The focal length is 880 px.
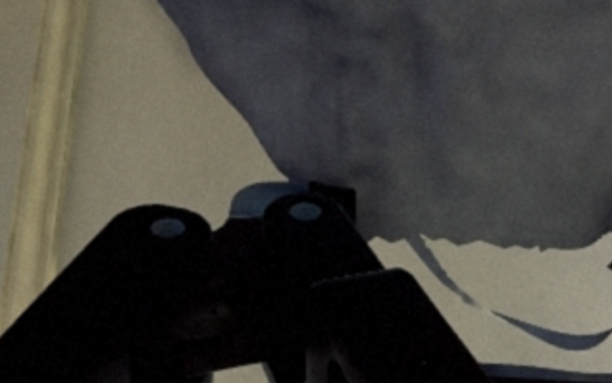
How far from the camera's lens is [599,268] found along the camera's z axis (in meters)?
0.29

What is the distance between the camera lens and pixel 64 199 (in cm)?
36.1

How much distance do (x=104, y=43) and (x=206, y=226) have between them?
0.934 ft

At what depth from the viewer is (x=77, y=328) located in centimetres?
9.8

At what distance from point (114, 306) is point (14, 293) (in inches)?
9.93

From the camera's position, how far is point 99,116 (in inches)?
14.61

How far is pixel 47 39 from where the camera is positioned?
0.38m

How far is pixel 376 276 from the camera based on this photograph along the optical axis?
0.10 metres

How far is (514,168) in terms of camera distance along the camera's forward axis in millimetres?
132

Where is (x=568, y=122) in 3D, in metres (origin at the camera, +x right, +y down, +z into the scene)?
(0.039, -0.010, 0.129)

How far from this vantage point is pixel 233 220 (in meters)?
0.13

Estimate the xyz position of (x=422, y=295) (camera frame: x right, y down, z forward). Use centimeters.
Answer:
(1.3, 1.2, 9.8)

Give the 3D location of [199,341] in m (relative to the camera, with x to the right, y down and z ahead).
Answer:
(-0.015, 0.021, 0.124)

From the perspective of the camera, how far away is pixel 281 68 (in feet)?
0.43

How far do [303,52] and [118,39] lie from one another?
0.27 metres
